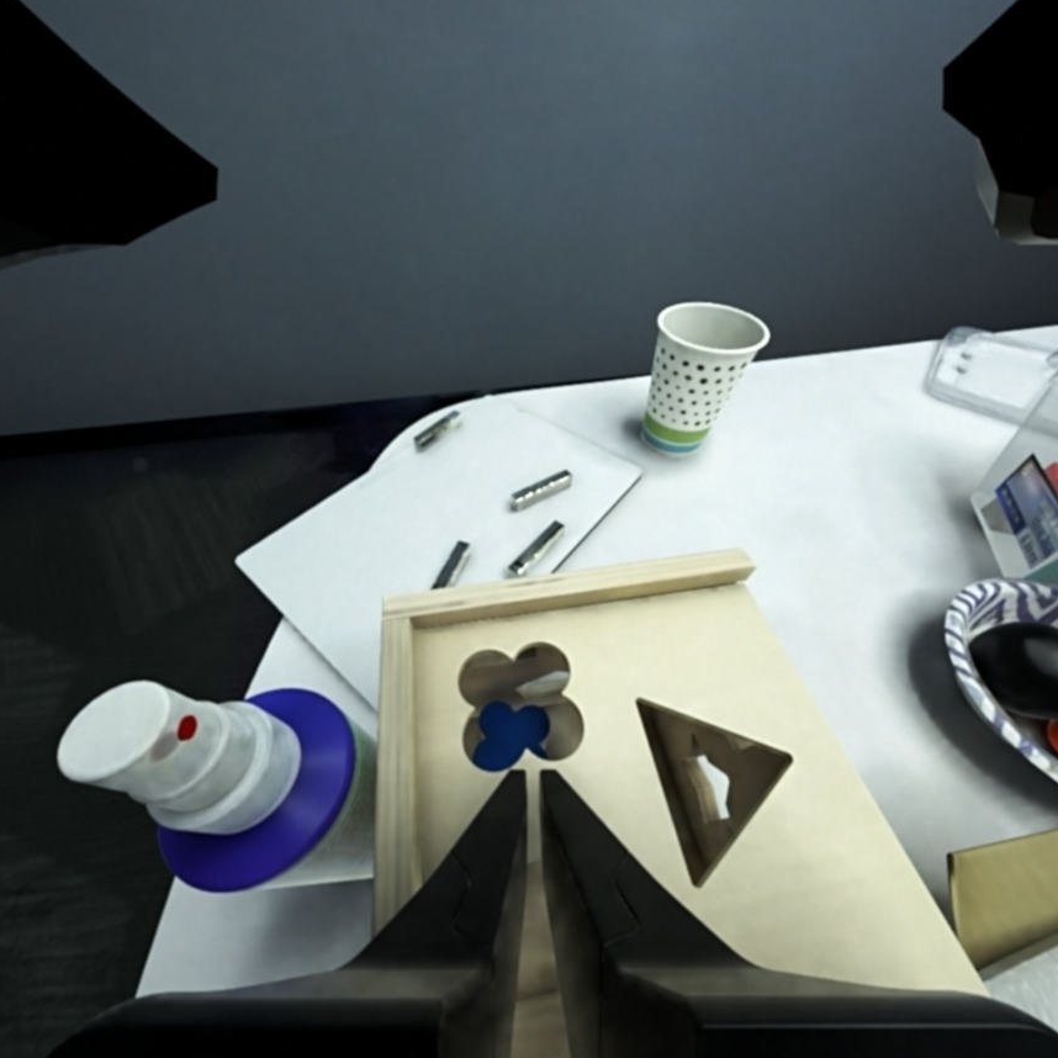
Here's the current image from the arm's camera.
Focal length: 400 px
Tell me how wide the patterned paper cup at <693, 402> is. Tell me briefly. -> 3 inches, roughly.
